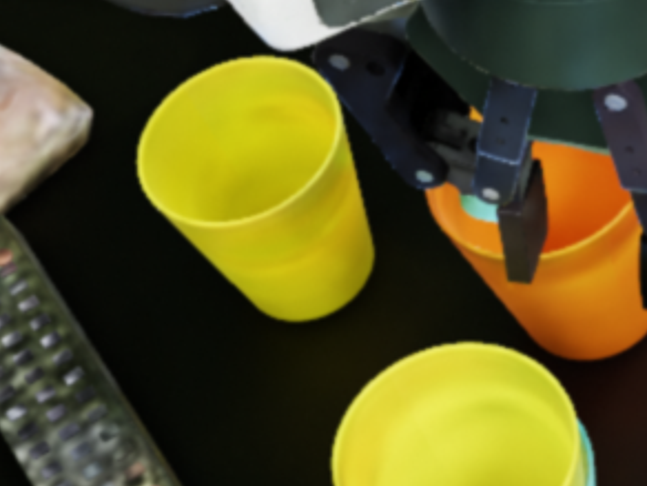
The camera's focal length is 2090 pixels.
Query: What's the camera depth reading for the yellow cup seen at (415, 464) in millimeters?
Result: The distance between the lens and the yellow cup seen at (415, 464) is 697 mm.
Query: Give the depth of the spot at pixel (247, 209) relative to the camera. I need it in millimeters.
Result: The camera sees the spot at pixel (247, 209) at a depth of 837 mm.
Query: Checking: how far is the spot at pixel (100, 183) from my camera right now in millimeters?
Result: The spot at pixel (100, 183) lies at roughly 893 mm from the camera.
